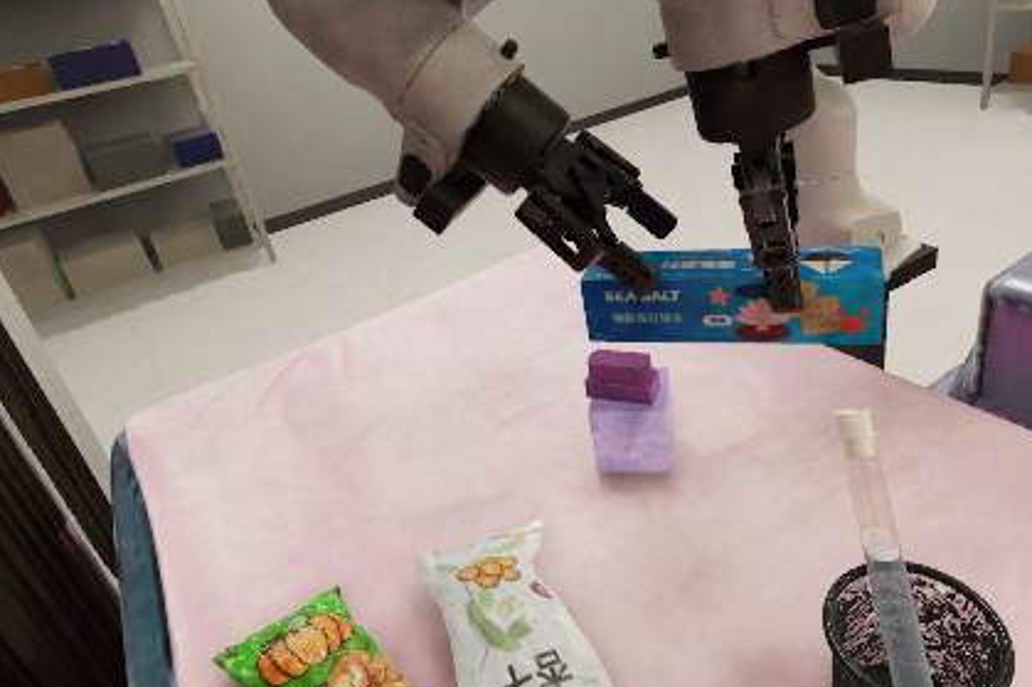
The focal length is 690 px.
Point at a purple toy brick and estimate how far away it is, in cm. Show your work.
Location: (634, 370)
Endpoints: (589, 372), (659, 380)
Span in pixels = sqrt((659 - 589)**2 + (380 - 372)**2) = 70 px
Real span ~ 6.3 cm
Depth = focal length * real span / span in pixels = 690 * 6.3 / 70 = 62.1 cm
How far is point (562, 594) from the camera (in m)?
0.535
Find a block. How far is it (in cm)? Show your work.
Location: (651, 439)
Endpoints: (588, 419), (674, 419)
Span in pixels = 674 - 588 = 86 px
Real span ~ 7.8 cm
Depth = focal length * real span / span in pixels = 690 * 7.8 / 86 = 62.6 cm
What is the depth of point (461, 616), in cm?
48.4
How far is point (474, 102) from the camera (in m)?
0.449
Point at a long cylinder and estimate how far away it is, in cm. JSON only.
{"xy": [900, 658], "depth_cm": 37.9}
